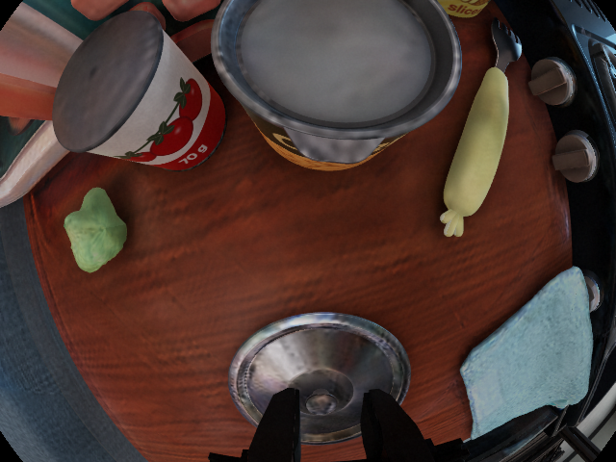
Q: Compute the norm of the vector from the green broccoli at (89, 244) to the light blue folded towel at (541, 346).
A. 13 centimetres
B. 26 centimetres
A: B. 26 centimetres
Q: distance from camera to the light blue folded towel at (541, 346)?
A. 44 centimetres
B. 21 centimetres
C. 10 centimetres
D. 93 centimetres
A: C. 10 centimetres
Q: Could you check which is nearer to the camera, the point at (139, 281) or the green broccoli at (89, 244)?
A. the point at (139, 281)
B. the green broccoli at (89, 244)
A: B. the green broccoli at (89, 244)
